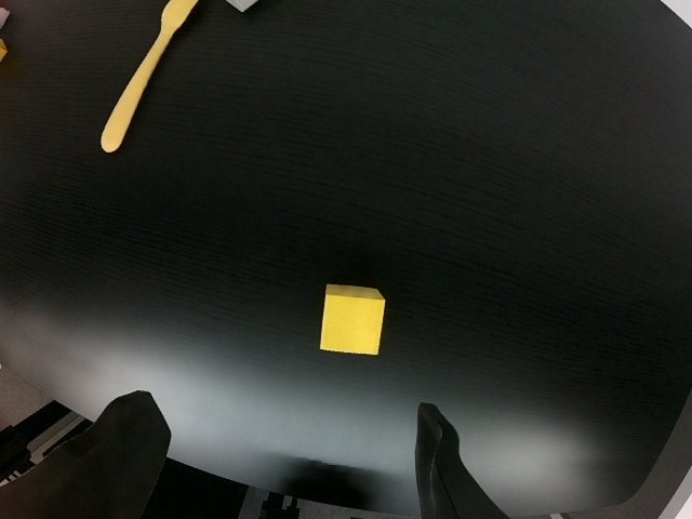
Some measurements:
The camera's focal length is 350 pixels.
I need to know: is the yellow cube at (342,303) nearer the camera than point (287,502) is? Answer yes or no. yes
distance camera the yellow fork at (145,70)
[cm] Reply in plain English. Its depth is about 20.7 cm.
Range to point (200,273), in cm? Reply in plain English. It's 22.8 cm away.
